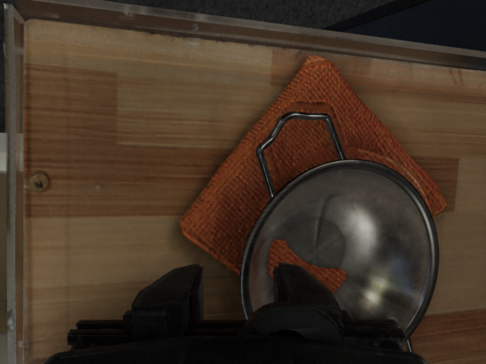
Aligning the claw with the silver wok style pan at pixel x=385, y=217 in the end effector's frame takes 70 mm to the right and 22 mm up.
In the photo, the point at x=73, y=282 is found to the left of the gripper.
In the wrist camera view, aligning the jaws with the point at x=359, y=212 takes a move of 59 mm to the right and 24 mm up.
